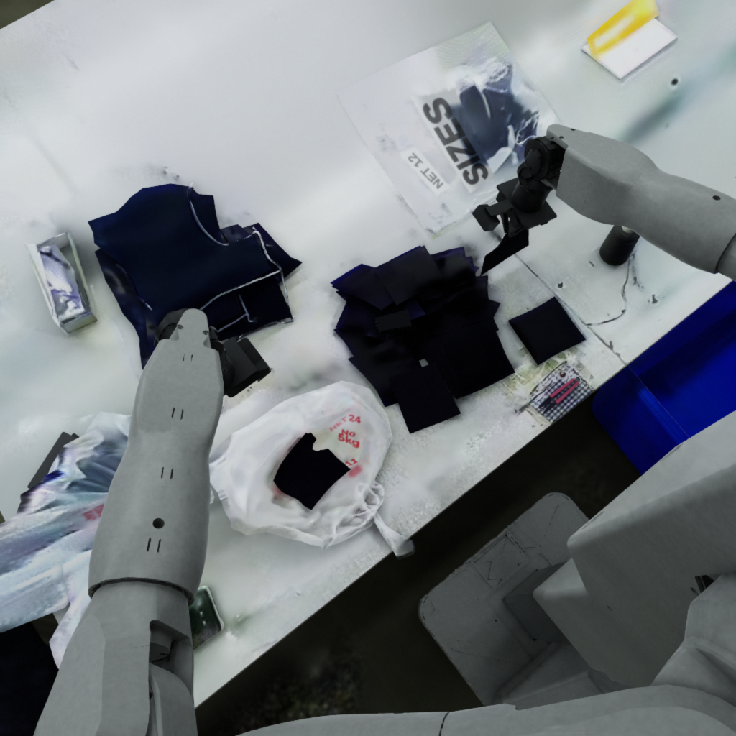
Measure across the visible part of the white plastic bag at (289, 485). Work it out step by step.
True size ≈ 30.0 cm
Endpoints: (220, 500), (380, 467)
Apparent size = √((380 − 220)² + (500 − 467)²) = 163 px
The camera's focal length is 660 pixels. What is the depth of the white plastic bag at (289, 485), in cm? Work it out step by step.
Distance from the camera = focal length × true size ÷ apparent size = 660 × 30.0 ÷ 163 = 121.5 cm
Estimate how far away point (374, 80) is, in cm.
161.2
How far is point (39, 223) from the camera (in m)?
1.515
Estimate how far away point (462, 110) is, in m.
1.525
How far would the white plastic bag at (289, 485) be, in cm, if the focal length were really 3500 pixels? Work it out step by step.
Distance from the camera = focal length × true size ÷ apparent size = 3500 × 30.0 ÷ 163 = 644.2 cm
